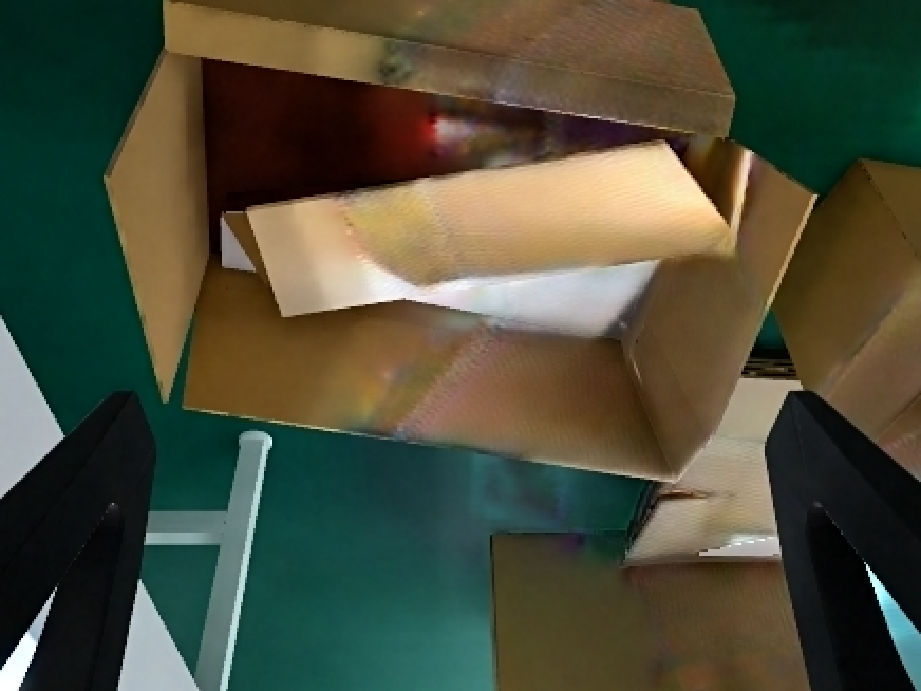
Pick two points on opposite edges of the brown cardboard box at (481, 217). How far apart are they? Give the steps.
Real size ~ 50.5 cm
Opposite edges: (124, 132), (777, 288)
Size in pixels = sqrt((777 - 124)**2 + (288 - 132)**2) = 671 px
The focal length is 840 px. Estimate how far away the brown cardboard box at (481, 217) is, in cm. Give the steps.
Depth = focal length * real size / size in pixels = 840 * 50.5 / 671 = 63.2 cm
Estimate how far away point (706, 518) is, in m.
1.51
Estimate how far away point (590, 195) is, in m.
0.64
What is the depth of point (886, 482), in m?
0.09
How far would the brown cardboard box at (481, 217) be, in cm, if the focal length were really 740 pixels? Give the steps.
Depth = focal length * real size / size in pixels = 740 * 50.5 / 671 = 55.7 cm
